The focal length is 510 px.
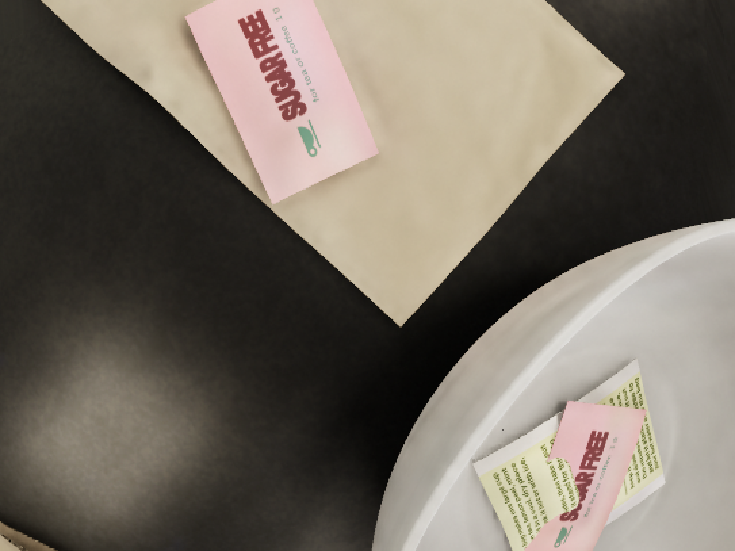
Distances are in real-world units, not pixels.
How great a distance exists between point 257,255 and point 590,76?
11.5cm

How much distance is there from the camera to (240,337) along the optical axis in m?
0.138

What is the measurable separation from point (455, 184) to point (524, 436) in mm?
77

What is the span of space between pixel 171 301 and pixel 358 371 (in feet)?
0.186

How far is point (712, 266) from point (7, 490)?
232mm

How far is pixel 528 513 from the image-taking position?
14.4 cm

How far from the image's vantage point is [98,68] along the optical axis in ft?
0.406

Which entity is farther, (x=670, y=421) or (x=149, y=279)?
(x=670, y=421)

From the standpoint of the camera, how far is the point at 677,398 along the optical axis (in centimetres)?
15.5

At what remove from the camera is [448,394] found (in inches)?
3.77

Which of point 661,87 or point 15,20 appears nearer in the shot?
point 15,20

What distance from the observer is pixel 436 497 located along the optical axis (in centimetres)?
7.3

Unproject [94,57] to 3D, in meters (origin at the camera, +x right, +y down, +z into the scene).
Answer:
(-0.079, -0.064, 0.123)

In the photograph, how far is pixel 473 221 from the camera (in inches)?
5.57

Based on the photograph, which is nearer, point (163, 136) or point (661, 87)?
point (163, 136)

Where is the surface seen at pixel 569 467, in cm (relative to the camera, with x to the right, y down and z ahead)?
(6.4, 6.0, 14.3)

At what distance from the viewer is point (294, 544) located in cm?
14.7
